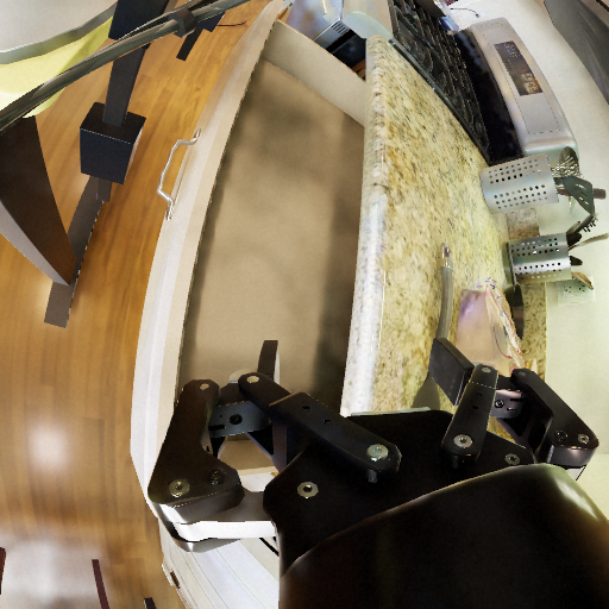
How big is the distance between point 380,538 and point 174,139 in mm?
1323

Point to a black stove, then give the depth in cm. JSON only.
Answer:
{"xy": [465, 82], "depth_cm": 64.7}

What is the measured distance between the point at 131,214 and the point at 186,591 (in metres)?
1.326

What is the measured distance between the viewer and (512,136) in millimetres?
606

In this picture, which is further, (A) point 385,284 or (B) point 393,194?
(B) point 393,194

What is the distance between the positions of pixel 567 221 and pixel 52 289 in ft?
5.016

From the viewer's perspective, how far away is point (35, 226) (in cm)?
28.2

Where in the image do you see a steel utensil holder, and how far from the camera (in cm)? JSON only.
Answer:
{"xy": [546, 258], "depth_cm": 53.3}

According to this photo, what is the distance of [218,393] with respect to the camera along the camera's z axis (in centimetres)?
10.2

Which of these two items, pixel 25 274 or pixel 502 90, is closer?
pixel 502 90

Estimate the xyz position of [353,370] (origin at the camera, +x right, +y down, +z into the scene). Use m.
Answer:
(0.049, 0.065, 0.287)

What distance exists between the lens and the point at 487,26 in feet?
2.082

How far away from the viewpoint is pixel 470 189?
20.25 inches

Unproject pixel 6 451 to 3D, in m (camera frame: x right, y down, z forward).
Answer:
(-1.011, 0.498, 0.551)

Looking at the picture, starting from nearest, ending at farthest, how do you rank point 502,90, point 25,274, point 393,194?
point 393,194 < point 502,90 < point 25,274

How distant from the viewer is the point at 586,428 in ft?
0.211

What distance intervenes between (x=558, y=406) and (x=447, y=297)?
11.20 inches

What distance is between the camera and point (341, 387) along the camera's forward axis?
484mm

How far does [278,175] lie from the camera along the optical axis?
16.78 inches
